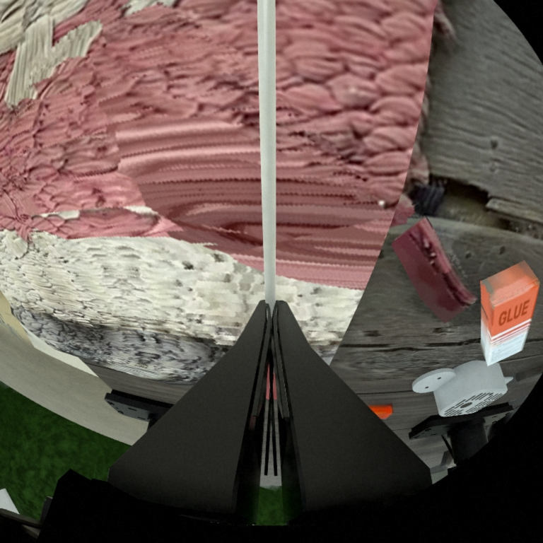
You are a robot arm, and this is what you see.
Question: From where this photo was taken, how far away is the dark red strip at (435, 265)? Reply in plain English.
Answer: 124 mm, roughly.

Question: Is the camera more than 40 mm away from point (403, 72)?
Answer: Yes.

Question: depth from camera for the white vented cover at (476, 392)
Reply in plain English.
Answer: The depth is 187 mm.

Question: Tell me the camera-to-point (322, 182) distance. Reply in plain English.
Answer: It's roughly 94 mm from the lens.

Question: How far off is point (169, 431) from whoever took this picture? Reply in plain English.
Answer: Roughly 39 mm from the viewpoint.

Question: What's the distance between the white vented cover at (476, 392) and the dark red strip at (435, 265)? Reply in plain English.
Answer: It comes to 168 mm.

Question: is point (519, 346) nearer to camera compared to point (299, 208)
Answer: No.

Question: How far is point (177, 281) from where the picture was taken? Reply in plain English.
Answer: Its depth is about 134 mm.

